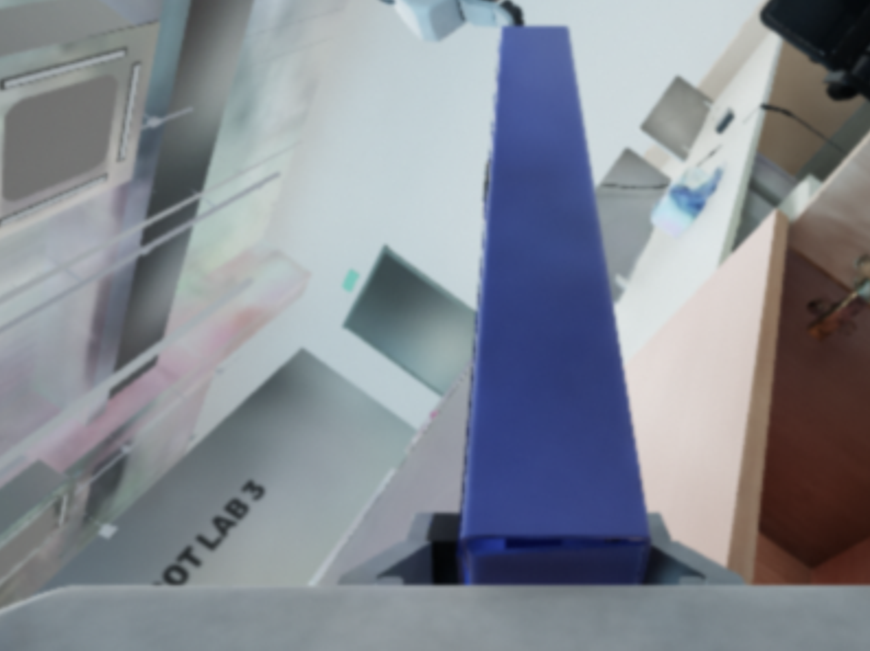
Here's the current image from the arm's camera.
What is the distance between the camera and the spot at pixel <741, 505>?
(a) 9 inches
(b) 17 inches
(b) 17 inches
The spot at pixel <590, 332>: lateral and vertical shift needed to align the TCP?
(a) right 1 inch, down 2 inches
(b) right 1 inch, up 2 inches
(b) right 1 inch, up 2 inches
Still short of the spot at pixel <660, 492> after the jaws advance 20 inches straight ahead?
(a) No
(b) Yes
(a) No
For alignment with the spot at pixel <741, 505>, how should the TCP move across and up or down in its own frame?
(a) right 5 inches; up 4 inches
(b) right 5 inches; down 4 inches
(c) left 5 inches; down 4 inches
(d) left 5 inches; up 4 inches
(b) right 5 inches; down 4 inches
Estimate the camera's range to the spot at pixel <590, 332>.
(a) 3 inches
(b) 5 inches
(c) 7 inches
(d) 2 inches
(c) 7 inches
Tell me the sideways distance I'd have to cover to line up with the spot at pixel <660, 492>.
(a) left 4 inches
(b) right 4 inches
(b) right 4 inches
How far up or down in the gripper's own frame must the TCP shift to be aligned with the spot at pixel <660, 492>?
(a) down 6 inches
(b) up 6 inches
(a) down 6 inches
